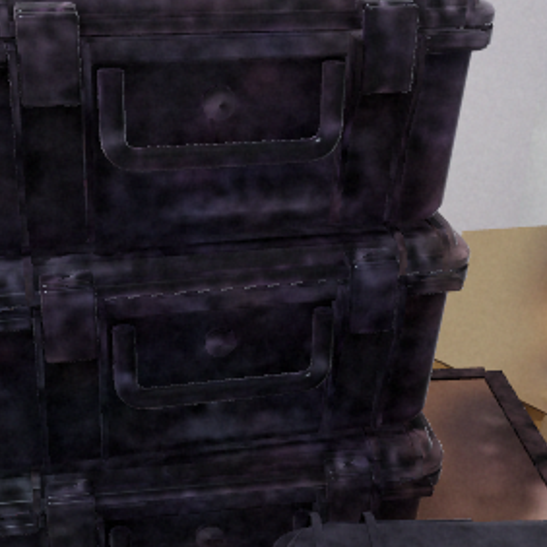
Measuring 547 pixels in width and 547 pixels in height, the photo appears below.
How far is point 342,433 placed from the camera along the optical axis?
590 millimetres

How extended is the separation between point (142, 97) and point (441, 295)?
0.19 m

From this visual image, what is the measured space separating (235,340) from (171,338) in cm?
3.2

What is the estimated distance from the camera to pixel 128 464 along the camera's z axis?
0.56m

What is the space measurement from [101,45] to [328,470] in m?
0.26

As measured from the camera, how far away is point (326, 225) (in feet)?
1.74

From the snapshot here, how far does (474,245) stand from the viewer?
1341 mm

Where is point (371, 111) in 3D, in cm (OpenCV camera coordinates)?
(4.7, -7.7, 50.1)

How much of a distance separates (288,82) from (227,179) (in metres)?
0.05

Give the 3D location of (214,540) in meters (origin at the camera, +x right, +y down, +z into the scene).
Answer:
(-0.033, 0.149, 0.581)

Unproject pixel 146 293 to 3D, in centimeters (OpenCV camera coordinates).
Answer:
(-6.1, 1.0, 50.0)

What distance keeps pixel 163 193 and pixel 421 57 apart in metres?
0.13

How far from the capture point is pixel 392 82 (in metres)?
0.48

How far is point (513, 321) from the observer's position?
123.7 centimetres

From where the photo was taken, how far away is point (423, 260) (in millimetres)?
533

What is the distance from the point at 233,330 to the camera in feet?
1.74

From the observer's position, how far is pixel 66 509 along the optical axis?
0.54 meters
